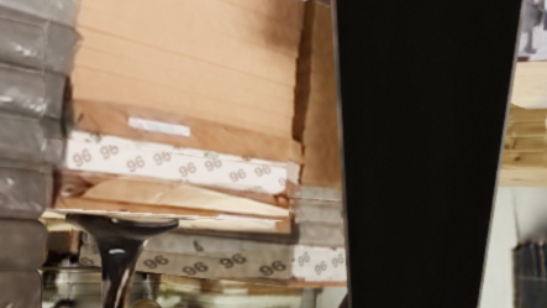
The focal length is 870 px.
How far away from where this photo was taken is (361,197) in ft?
0.14

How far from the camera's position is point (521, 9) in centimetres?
3.2

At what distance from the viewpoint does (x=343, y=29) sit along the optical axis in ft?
0.11

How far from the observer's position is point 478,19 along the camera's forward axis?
0.107ft

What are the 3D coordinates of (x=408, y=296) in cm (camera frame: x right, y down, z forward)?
(0.7, 0.8, 4.8)

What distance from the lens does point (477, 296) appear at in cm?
4.8

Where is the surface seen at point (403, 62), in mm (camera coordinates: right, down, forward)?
(5, -4, 35)

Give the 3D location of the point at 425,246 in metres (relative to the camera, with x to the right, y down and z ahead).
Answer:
(0.008, 0.005, 0.044)

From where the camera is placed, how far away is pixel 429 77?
0.04 metres

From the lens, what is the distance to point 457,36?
33mm

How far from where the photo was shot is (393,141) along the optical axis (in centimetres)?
3.8

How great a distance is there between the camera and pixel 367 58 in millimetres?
35
